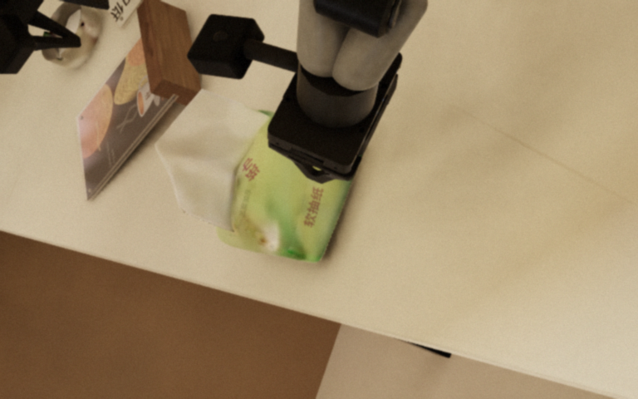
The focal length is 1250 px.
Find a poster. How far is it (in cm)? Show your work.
Location: (167, 35)
Edges: (84, 197), (186, 17)
Size in the image = √((186 - 84)² + (197 - 17)²) = 207 px
True size ≈ 22.8 cm
Distance = focal length × true size / size in the image = 1250 × 22.8 / 207 = 137.7 cm
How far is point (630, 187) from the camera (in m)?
0.875
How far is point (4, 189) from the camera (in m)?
1.539
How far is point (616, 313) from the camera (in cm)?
84.8
